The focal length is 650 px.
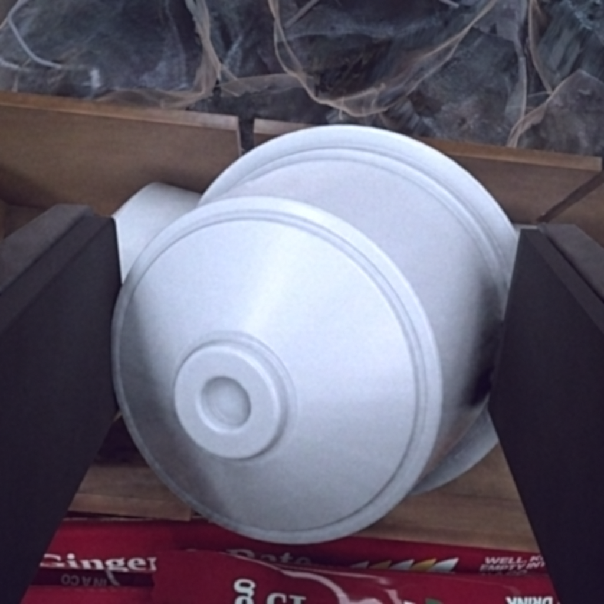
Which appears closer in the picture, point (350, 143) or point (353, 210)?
point (353, 210)

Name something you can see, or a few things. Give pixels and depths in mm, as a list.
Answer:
- white coffee capsule (226, 328): 61 mm

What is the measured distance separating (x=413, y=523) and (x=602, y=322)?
69 millimetres

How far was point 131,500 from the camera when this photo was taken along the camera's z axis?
4.24 inches

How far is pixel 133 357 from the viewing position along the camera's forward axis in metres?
0.070

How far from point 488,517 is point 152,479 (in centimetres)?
7.0

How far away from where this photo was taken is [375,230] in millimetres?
63

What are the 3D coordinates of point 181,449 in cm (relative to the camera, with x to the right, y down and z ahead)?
(-1.3, 1.5, 6.7)

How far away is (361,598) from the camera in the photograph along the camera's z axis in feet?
0.393

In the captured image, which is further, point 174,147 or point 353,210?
point 174,147

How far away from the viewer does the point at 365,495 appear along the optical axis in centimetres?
6.4

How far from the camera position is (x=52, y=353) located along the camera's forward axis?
2.27 inches

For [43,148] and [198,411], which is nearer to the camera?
[198,411]

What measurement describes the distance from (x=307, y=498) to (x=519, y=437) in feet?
0.076

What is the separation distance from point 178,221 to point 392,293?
0.94 inches

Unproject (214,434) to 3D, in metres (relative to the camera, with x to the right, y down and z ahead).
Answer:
(-0.008, 0.013, 0.061)

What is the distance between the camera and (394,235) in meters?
0.065

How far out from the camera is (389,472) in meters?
0.063
